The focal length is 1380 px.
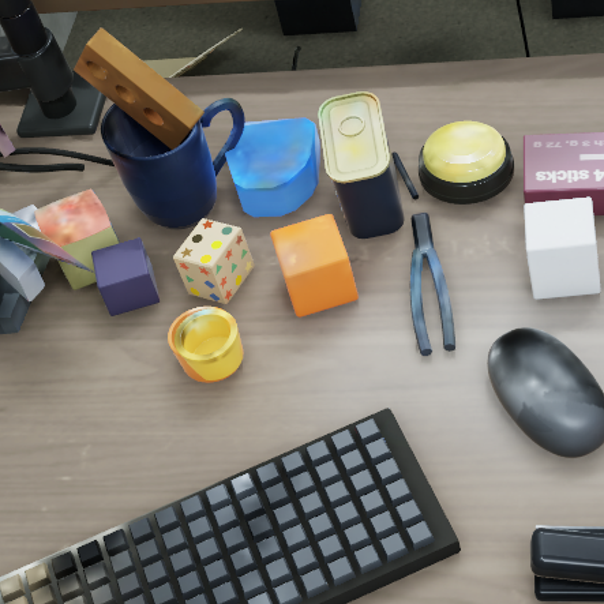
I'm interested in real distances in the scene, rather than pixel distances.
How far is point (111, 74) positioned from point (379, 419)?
37.1 cm

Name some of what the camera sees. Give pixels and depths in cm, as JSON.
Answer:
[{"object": "bright blue block", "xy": [293, 161], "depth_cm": 121.4}, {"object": "black keyboard", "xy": [233, 550], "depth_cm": 99.8}, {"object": "small white box", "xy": [565, 276], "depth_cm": 108.9}, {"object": "patterned cream cube", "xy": [222, 252], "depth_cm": 114.2}, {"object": "maroon pack", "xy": [561, 176], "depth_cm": 114.4}]

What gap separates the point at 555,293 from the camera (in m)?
1.104

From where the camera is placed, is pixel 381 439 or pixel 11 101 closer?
pixel 381 439

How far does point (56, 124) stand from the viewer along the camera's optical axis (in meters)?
1.345

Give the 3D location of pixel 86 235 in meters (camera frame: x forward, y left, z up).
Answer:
(1.174, 0.181, 0.056)

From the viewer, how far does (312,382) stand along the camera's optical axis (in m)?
1.103

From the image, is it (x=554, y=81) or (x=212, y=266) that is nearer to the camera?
(x=212, y=266)

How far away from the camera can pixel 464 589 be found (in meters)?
0.963

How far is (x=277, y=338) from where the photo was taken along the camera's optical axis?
3.736ft

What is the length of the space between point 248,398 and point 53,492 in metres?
0.168

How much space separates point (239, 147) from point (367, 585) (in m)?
0.444

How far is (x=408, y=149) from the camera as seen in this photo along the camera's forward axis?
1.249m

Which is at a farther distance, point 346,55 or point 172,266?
point 346,55

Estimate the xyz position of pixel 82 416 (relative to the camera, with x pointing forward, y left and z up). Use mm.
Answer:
(1127, 178, -93)

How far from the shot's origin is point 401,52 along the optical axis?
8.247 ft

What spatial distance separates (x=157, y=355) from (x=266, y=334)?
9.3cm

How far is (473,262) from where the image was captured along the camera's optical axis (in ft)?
3.771
